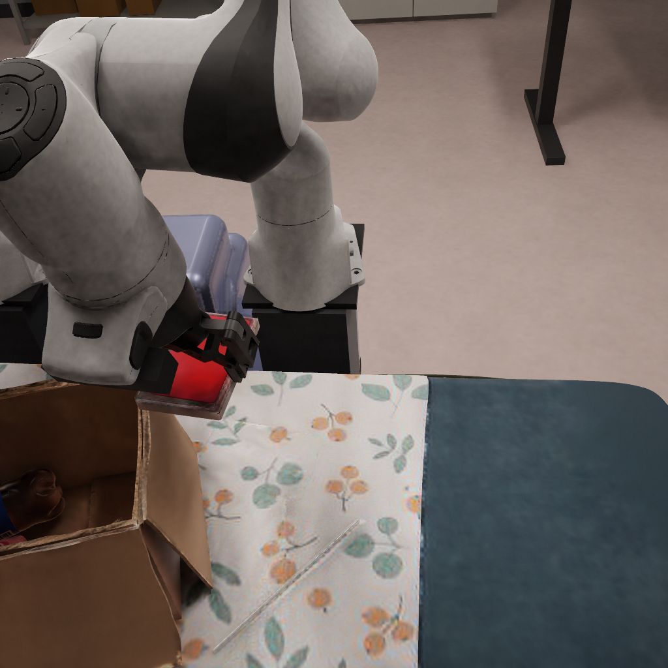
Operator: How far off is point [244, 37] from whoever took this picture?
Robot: 41.1 cm.
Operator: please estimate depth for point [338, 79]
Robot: 76.5 cm.
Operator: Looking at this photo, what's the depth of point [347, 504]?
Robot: 78.2 cm.
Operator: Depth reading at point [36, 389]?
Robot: 71.7 cm.
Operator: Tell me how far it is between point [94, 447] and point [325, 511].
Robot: 26.7 cm.
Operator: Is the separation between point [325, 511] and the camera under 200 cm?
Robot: Yes.
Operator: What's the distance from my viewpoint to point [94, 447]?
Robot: 78.3 cm.
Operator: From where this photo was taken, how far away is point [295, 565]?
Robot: 73.2 cm.
